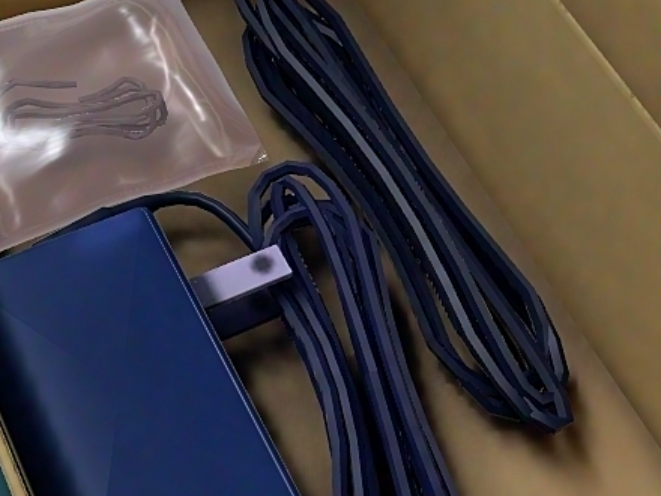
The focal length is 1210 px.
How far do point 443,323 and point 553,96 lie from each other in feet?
0.148

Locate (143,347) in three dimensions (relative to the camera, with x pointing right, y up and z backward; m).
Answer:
(-0.027, -0.015, -0.179)

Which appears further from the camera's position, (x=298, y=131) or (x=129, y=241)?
(x=298, y=131)

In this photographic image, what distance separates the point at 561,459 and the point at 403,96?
79 millimetres

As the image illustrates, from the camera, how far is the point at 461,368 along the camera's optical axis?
20.0 centimetres

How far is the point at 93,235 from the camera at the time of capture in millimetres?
188

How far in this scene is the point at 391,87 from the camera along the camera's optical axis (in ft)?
0.787

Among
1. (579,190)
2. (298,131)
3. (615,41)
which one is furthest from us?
(298,131)

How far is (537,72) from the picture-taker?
7.70 inches

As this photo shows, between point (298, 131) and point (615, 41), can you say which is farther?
point (298, 131)

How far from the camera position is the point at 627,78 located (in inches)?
6.86

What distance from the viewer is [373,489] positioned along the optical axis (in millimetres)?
182

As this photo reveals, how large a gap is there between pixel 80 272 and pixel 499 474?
0.247 ft

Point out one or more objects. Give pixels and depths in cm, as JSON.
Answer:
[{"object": "clear plastic bag", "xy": [65, 136], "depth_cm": 20.4}, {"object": "power adapter", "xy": [144, 457], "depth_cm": 17.0}, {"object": "black cable", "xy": [388, 184], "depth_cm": 20.9}]

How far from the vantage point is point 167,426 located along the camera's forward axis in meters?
0.172

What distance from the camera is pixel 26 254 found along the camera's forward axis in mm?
185

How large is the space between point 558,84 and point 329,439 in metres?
0.066

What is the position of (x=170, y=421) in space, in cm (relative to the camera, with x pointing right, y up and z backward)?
(-2.3, -2.5, -17.3)
